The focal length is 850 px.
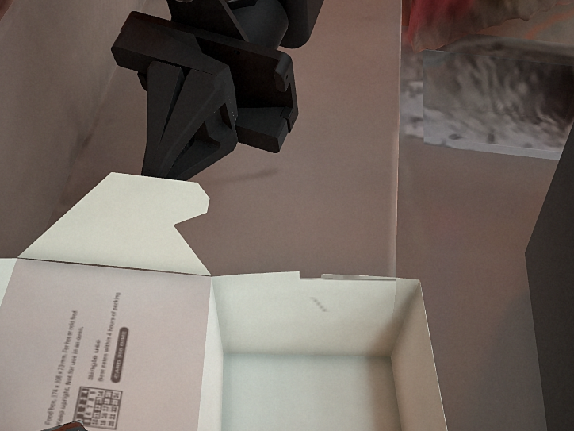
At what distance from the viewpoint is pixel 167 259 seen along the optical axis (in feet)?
1.560

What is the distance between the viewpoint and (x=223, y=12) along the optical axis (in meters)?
0.456

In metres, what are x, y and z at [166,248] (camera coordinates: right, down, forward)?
(-0.067, 0.018, 0.472)

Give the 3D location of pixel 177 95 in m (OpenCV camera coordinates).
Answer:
(-0.061, -0.066, 0.469)

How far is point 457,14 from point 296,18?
0.545 m

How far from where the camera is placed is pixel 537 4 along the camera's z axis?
102.2 centimetres

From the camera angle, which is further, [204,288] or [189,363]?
[204,288]

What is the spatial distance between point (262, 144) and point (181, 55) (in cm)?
7.5

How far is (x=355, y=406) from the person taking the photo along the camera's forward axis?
507 millimetres

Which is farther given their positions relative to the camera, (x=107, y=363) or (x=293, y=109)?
(x=293, y=109)

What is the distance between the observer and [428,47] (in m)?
1.048

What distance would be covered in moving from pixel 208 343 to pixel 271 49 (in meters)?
0.164

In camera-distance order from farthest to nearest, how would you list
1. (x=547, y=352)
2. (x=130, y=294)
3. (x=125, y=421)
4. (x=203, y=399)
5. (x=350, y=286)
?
(x=547, y=352) → (x=350, y=286) → (x=130, y=294) → (x=203, y=399) → (x=125, y=421)

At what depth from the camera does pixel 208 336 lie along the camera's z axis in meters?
0.462

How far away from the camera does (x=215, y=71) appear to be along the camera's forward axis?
0.463 metres

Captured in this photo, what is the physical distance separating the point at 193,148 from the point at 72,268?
9.9 centimetres

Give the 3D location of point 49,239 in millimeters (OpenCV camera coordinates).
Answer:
(-130, 13, 465)

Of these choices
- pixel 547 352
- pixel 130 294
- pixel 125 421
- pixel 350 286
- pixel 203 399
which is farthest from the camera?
pixel 547 352

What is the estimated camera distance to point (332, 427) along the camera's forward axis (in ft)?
1.627

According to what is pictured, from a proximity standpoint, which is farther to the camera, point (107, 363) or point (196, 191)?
point (196, 191)

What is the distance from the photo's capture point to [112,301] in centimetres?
45.7

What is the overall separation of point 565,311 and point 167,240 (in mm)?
328

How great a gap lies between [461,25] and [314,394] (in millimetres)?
649
